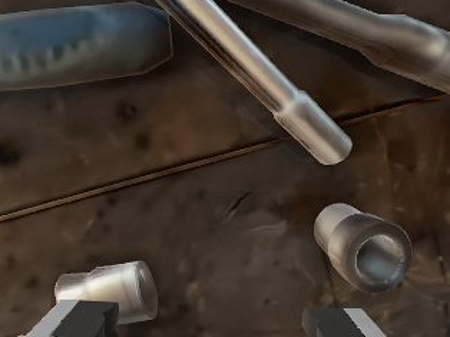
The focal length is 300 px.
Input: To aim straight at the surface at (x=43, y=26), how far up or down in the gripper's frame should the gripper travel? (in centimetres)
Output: 9.7 cm up
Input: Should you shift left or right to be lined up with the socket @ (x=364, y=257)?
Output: right
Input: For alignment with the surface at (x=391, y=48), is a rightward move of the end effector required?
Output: yes
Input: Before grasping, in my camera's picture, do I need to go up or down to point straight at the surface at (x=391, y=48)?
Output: up
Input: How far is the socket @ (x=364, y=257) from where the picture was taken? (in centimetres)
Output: about 14.4 cm
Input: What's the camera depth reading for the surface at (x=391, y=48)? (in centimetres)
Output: about 13.1 cm
